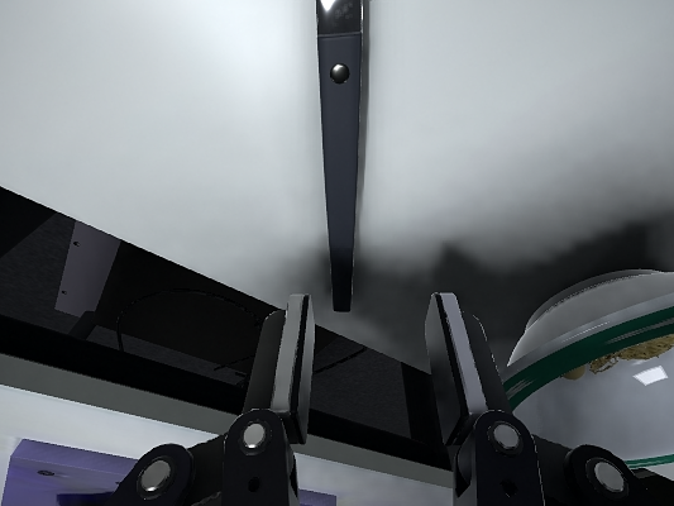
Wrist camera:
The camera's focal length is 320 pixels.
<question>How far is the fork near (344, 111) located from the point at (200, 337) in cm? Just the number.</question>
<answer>80.0</answer>
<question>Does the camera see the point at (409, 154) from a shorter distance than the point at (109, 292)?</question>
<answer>Yes</answer>
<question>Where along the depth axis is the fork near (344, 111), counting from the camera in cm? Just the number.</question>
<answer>9.0</answer>
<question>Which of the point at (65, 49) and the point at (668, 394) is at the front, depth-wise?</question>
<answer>point at (65, 49)</answer>
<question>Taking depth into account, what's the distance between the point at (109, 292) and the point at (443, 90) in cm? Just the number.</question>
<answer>78.1</answer>
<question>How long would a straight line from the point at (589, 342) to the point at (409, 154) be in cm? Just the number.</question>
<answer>8.2</answer>
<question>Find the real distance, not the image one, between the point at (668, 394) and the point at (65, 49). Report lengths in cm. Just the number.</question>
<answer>29.7</answer>
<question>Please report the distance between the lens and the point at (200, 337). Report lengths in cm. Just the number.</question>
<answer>78.1</answer>
